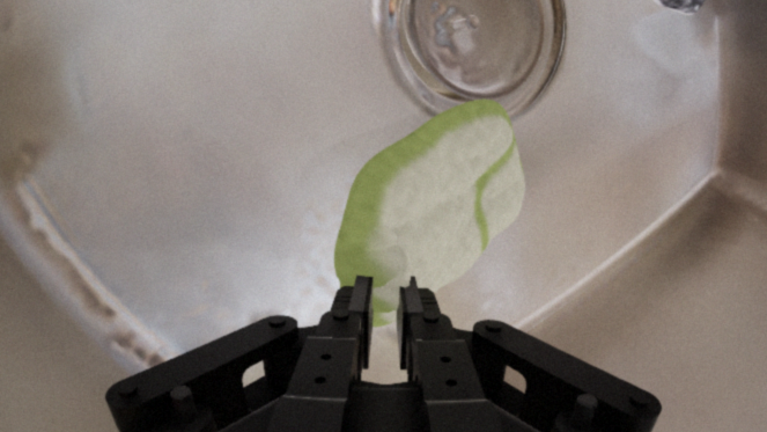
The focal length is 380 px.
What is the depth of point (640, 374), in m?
0.20
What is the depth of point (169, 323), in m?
0.17
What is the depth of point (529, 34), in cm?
18.9
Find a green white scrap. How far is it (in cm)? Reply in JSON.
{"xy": [444, 209], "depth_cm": 16.8}
